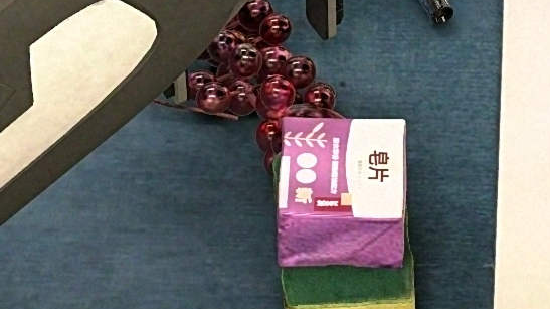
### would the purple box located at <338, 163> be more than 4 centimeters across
yes

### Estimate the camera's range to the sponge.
143 centimeters

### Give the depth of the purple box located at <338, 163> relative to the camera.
144 centimeters

